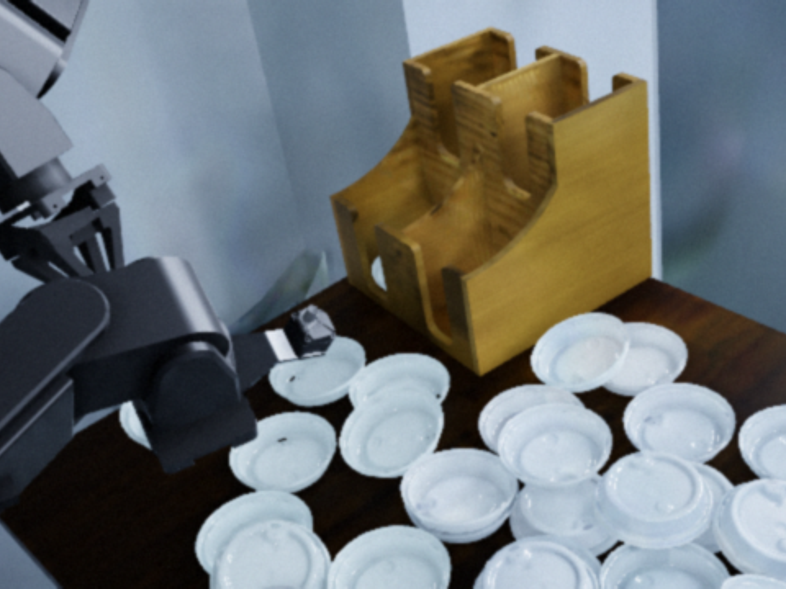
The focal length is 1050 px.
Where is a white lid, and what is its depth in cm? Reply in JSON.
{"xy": [526, 449], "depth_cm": 85.0}
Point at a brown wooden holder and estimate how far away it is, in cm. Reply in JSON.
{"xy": [464, 233], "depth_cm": 103.4}
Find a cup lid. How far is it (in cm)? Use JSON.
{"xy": [405, 411], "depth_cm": 90.2}
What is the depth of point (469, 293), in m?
0.915
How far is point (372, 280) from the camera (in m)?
1.087
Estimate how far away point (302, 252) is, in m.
2.068
